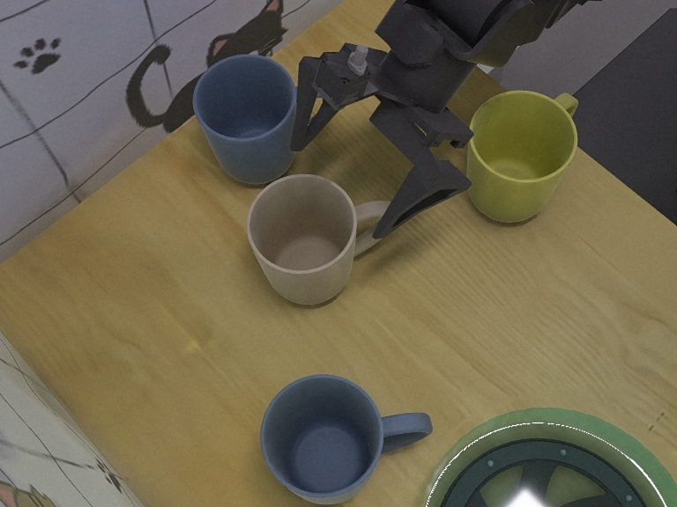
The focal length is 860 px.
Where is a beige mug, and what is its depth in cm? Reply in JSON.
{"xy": [308, 254], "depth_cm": 77.7}
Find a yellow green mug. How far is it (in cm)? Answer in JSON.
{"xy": [501, 145], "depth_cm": 78.9}
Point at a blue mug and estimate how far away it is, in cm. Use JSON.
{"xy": [239, 123], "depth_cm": 82.4}
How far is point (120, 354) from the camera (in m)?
0.75
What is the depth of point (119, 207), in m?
0.81
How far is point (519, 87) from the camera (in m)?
1.73
